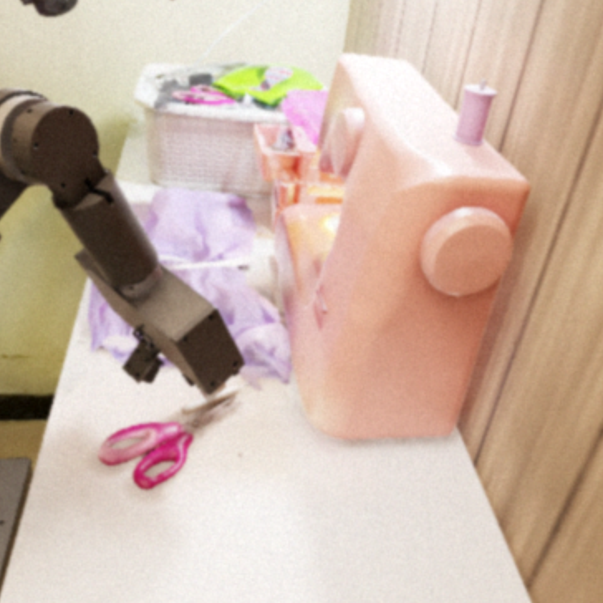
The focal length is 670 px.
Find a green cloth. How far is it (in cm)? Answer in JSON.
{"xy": [246, 82], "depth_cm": 117.0}
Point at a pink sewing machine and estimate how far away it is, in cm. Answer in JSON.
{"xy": [358, 297], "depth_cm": 61.9}
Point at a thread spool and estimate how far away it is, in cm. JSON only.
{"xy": [476, 103], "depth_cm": 60.2}
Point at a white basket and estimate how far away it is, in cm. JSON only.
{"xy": [270, 115], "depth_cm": 108.4}
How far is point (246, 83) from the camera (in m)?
1.165
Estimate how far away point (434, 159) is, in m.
0.574
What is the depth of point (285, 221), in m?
0.939
